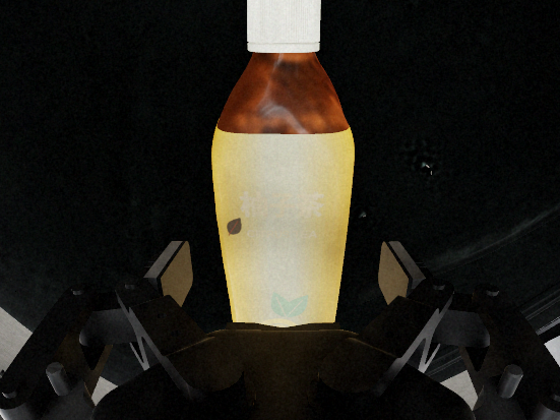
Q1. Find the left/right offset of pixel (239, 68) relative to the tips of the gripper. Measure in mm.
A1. Left 23 mm

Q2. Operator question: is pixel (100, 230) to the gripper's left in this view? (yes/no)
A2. Yes

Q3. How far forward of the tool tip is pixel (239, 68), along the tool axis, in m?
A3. Approx. 0.032 m

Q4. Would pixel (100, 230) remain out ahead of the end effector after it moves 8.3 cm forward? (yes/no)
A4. No

